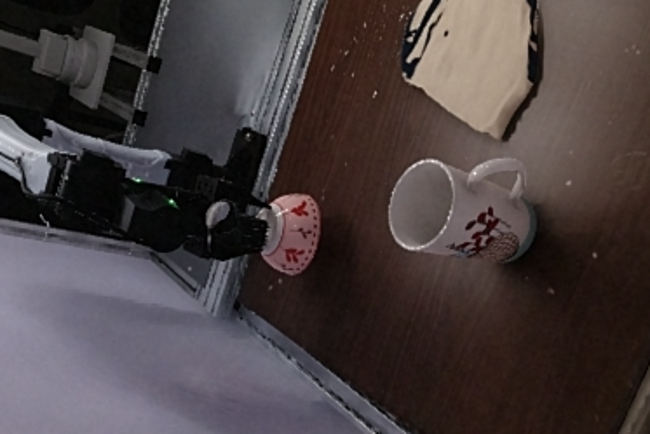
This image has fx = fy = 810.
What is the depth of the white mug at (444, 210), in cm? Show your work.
Actual size ≈ 15.5 cm
Endpoints: (388, 210), (534, 210)
Size in the image = 534 - 388 = 146 px
Distance = focal length * actual size / size in the image = 810 * 15.5 / 146 = 86.0 cm
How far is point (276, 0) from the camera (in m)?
1.32
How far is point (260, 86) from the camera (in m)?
1.33
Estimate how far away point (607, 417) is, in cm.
76.3
